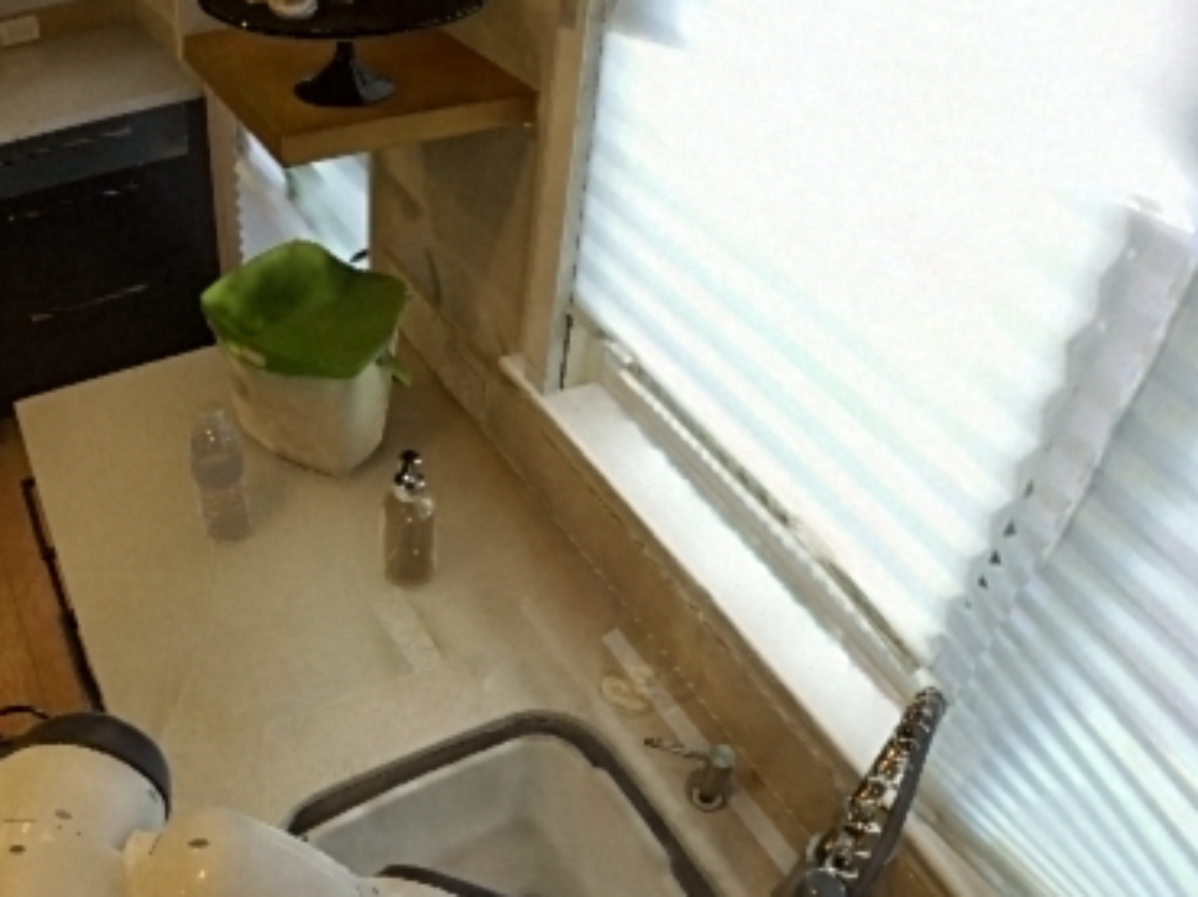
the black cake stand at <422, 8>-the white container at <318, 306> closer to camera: the black cake stand
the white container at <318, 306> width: 272 millimeters
